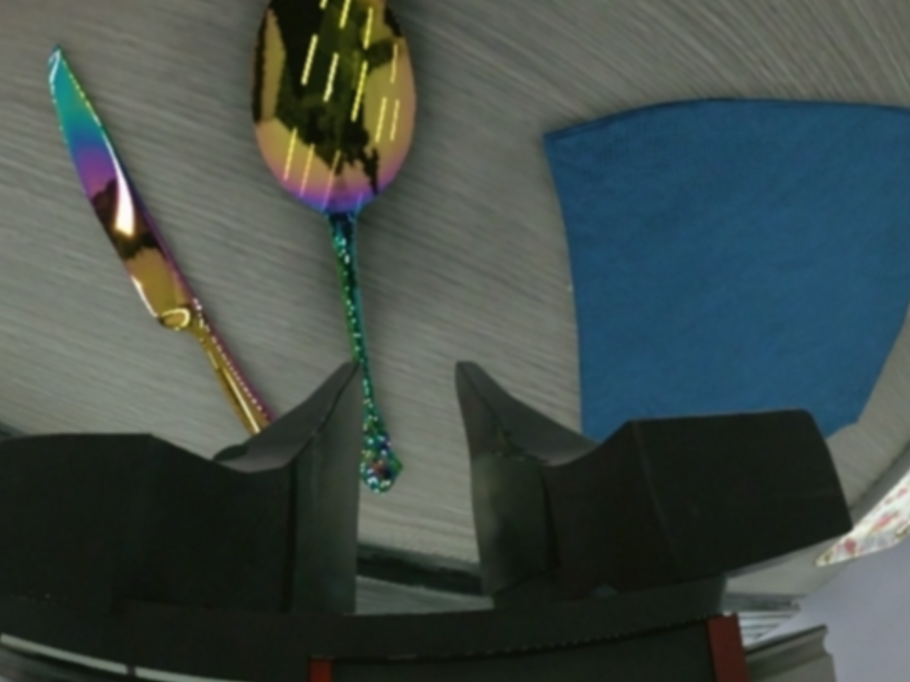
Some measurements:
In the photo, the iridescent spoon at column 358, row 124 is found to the left of the gripper.
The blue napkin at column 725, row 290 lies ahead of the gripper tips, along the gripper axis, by 35 mm.
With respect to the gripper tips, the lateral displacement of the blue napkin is 123 mm right.
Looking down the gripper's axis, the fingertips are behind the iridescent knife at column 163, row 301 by 27 mm.
